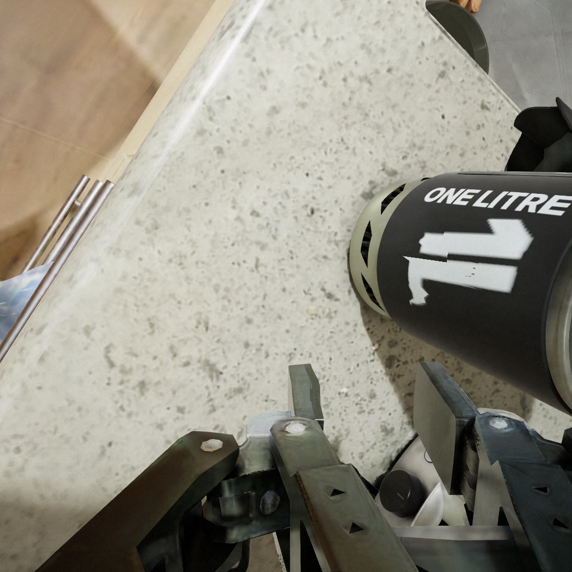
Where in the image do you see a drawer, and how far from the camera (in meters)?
[42, 245], 0.747 meters

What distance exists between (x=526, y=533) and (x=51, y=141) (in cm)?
112.4

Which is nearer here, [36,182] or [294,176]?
[294,176]

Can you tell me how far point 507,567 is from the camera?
0.288ft

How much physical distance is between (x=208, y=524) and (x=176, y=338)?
0.214 metres

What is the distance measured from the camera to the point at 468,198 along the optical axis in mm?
262

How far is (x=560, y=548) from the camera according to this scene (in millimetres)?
82

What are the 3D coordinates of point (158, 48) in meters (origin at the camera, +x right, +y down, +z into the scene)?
(-0.251, -0.469, 1.087)

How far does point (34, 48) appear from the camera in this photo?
100.9 cm

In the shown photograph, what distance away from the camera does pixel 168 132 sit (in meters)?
0.304

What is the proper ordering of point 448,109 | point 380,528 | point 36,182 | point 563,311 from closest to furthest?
1. point 380,528
2. point 563,311
3. point 448,109
4. point 36,182

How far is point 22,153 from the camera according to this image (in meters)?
1.035

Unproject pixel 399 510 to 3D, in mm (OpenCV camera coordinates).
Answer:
(71, 141, 346)

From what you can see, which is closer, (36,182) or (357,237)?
(357,237)

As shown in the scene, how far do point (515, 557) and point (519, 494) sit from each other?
1.0 centimetres

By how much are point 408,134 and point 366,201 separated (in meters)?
0.051

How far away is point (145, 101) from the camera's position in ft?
3.599

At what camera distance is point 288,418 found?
0.416 feet
